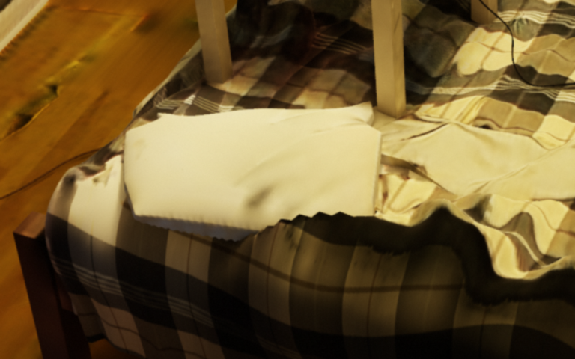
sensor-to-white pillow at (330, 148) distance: 4.38 metres
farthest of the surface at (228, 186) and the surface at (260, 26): The surface at (260, 26)
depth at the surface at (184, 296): 4.43 metres
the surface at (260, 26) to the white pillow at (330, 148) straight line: 0.70 metres
